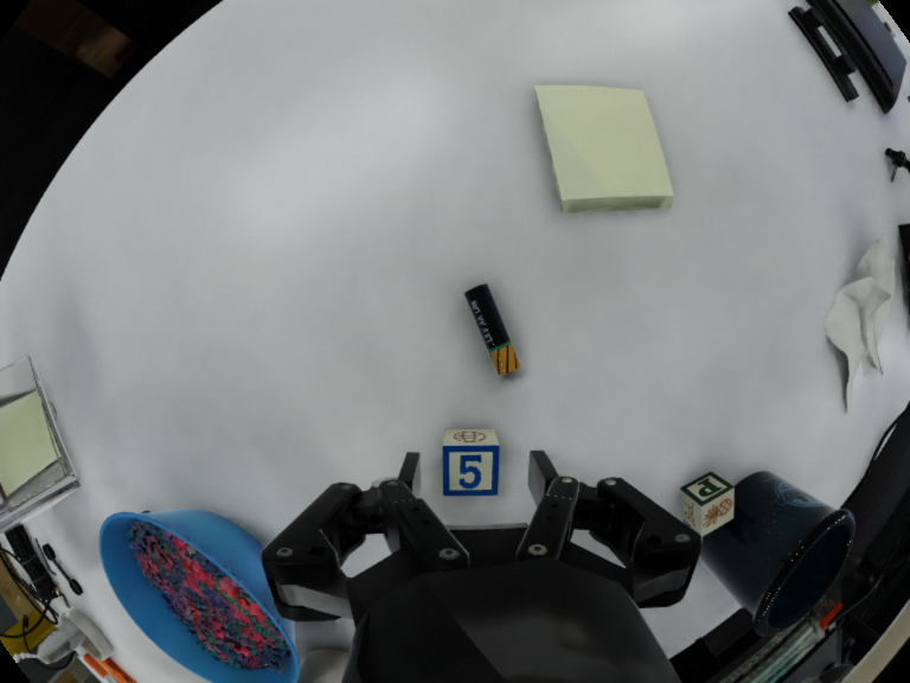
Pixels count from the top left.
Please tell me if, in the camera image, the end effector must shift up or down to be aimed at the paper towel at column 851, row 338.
Up, in the image.
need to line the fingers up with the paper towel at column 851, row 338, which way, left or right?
It's right for the paper towel at column 851, row 338.
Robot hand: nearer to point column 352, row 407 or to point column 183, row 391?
point column 352, row 407
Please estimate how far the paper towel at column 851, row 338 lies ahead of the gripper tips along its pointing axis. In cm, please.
1.2 cm from the fingertips.
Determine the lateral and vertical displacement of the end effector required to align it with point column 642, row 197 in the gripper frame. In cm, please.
10.2 cm right and 15.4 cm up should do it.
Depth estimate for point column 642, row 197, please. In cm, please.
Roughly 19.5 cm.
